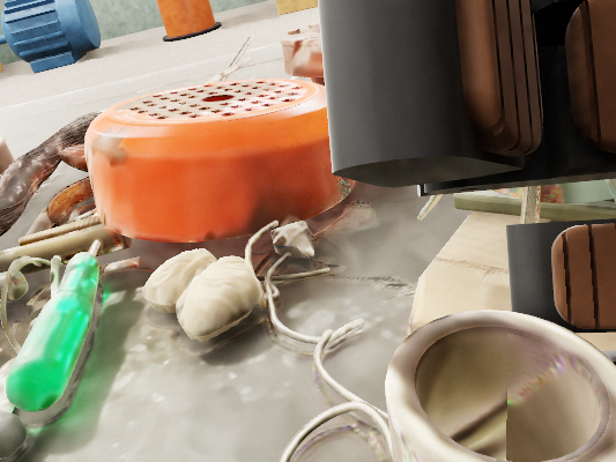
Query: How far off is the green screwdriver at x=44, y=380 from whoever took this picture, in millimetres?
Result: about 203 mm
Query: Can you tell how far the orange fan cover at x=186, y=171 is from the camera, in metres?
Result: about 0.259 m
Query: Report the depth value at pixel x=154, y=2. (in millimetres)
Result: about 1374 mm
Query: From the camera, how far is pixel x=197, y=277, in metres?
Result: about 0.234 m
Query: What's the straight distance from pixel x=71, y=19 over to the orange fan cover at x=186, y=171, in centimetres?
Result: about 101.9 cm
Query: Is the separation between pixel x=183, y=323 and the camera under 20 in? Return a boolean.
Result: true
